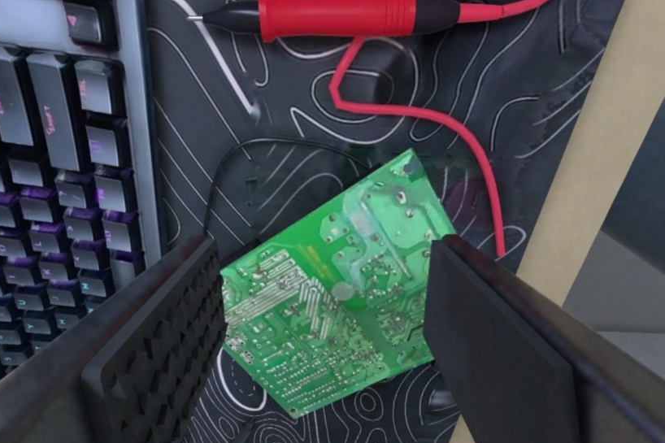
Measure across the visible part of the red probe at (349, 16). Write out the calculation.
Physical span ≈ 13.9 cm
Edge pixels: (189, 16), (500, 16)
Span in pixels = 500 − 189 = 311 px
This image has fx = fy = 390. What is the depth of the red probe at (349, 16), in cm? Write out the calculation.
Distance from the camera = focal length × physical span ÷ span in pixels = 390 × 13.9 ÷ 311 = 17.4 cm
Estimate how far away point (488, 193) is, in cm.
22.4
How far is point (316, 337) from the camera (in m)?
0.22
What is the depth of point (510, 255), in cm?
25.1
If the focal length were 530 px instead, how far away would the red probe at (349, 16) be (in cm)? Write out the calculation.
Distance from the camera = focal length × physical span ÷ span in pixels = 530 × 13.9 ÷ 311 = 23.7 cm
